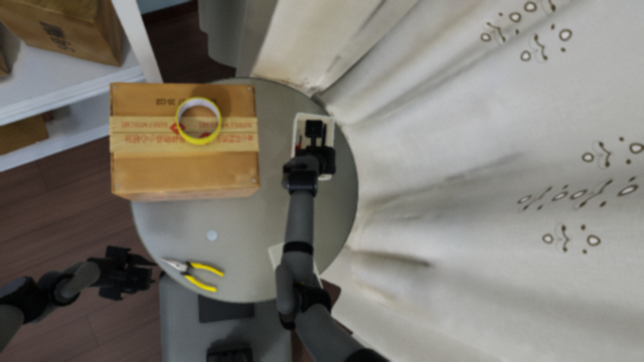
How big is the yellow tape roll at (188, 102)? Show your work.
Real span ~ 9.1 cm
Edges: (198, 97), (198, 144)
Span in the image = 144 - 97 = 47 px
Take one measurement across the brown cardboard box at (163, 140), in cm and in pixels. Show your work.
Real span ~ 28.4 cm
Edges: (109, 142), (258, 138)
Span in the image = sqrt((258 - 109)**2 + (142 - 138)**2) = 149 px
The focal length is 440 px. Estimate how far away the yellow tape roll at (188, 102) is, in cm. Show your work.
Depth = focal length * real span / span in the image = 440 * 9.1 / 47 = 85.2 cm
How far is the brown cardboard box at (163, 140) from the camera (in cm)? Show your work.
Depth = focal length * real span / span in the image = 440 * 28.4 / 149 = 83.9 cm
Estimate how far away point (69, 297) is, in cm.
77.7
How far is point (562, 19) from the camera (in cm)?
43.9
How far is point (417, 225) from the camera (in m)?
0.794
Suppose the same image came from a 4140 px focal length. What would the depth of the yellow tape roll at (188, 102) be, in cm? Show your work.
Depth = focal length * real span / span in the image = 4140 * 9.1 / 47 = 801.6 cm
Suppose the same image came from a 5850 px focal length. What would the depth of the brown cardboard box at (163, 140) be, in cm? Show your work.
Depth = focal length * real span / span in the image = 5850 * 28.4 / 149 = 1115.0 cm
